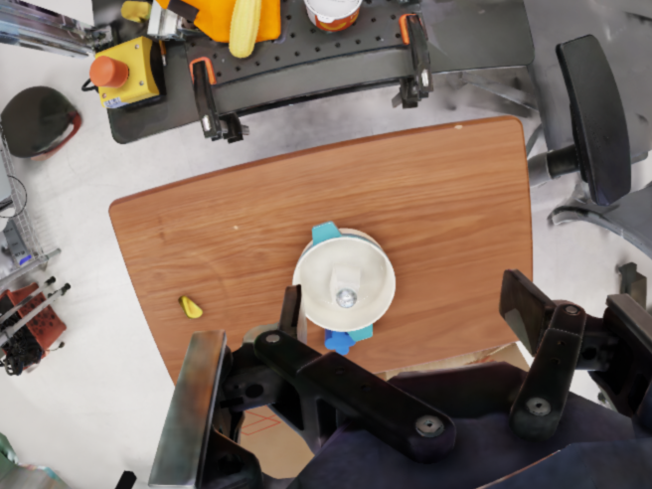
What's the depth of the salt cellar at pixel (x=348, y=285) in this frame?
Answer: 46.2 cm.
Can you measure the yellow corn at pixel (x=241, y=43) to the office chair at pixel (x=587, y=74)?
Answer: Roughly 45.8 cm.
How far away from the viewer does the spot at pixel (x=276, y=210) sit?
Answer: Roughly 49.8 cm from the viewpoint.
Which is at less depth: the emergency stop button box at pixel (x=119, y=70) or the clamp at pixel (x=411, y=86)?
Answer: Looks like the emergency stop button box.
